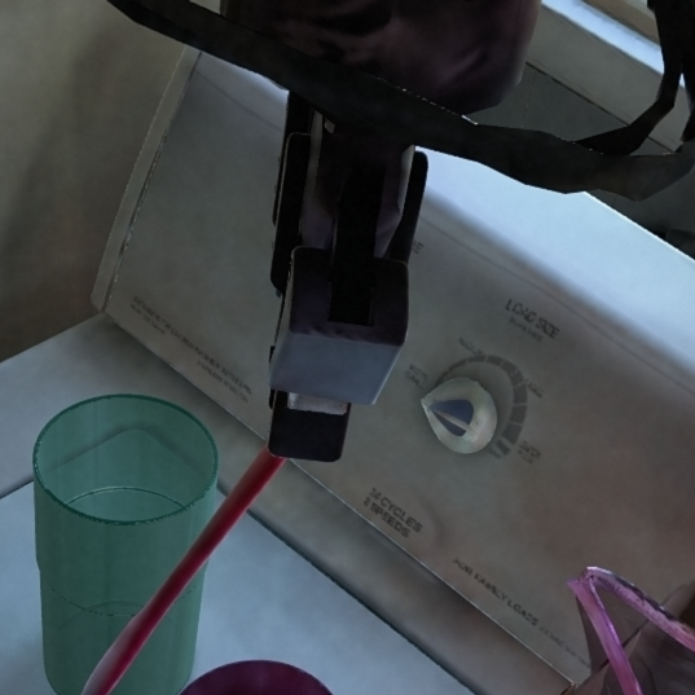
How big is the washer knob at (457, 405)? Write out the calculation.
Real size ≈ 3.8 cm
Opposite edges: (442, 383), (484, 446)
Size in pixels = √((484 − 442)² + (446 − 383)²) = 76 px
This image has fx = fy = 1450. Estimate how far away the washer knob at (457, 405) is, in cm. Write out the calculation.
Depth = focal length × real size ÷ size in pixels = 1450 × 3.8 ÷ 76 = 72.5 cm
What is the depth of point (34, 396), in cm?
83.0
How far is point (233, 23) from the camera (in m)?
0.234
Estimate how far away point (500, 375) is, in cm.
72.9
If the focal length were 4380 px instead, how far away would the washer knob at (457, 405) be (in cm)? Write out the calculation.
Depth = focal length × real size ÷ size in pixels = 4380 × 3.8 ÷ 76 = 219.0 cm
